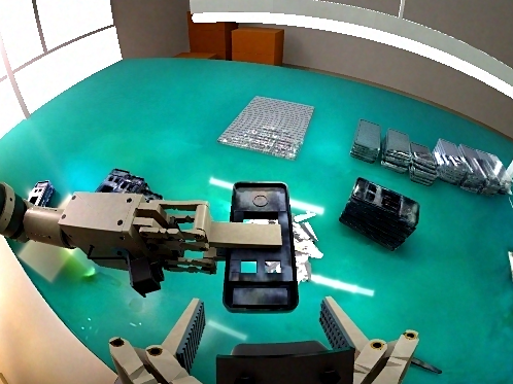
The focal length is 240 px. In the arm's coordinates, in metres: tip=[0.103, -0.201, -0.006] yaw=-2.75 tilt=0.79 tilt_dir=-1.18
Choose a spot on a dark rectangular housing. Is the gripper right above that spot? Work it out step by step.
Dark rectangular housing: at (267, 299)
Where the gripper would land: (261, 309)
Error right in the picture ~ 0.004 m
Error up in the picture ~ 0.007 m
Picture right, in the arm's axes = (cos(yaw), sin(yaw)) = (cos(-2.75), sin(-2.75)) = (-0.924, -0.382)
Picture up, in the arm's axes = (-sin(yaw), cos(yaw)) = (0.382, -0.924)
Move = error right * picture right + error up * picture up = 0.004 * (-0.924, -0.382) + 0.007 * (0.382, -0.924) = (-0.001, -0.008) m
Goal = tip + move = (0.103, -0.201) + (-0.001, -0.008) = (0.102, -0.209) m
Length of the move = sqrt((-0.001)**2 + (-0.008)**2) = 0.008 m
Lined up (within 0.02 m)? 0.008 < 0.02, so yes
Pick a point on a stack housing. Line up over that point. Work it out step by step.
Stack housing: at (360, 192)
Where the gripper would land: (261, 309)
Error right in the picture ~ 0.175 m
Error up in the picture ~ 0.206 m
Picture right, in the arm's axes = (cos(yaw), sin(yaw)) = (cos(-2.75), sin(-2.75)) = (-0.924, -0.382)
Picture up, in the arm's axes = (-sin(yaw), cos(yaw)) = (0.382, -0.924)
Move = error right * picture right + error up * picture up = 0.175 * (-0.924, -0.382) + 0.206 * (0.382, -0.924) = (-0.083, -0.257) m
Goal = tip + move = (0.103, -0.201) + (-0.083, -0.257) = (0.020, -0.458) m
Length of the move = sqrt((-0.083)**2 + (-0.257)**2) = 0.270 m
Lined up already (within 0.02 m)? 0.270 >= 0.02, so no
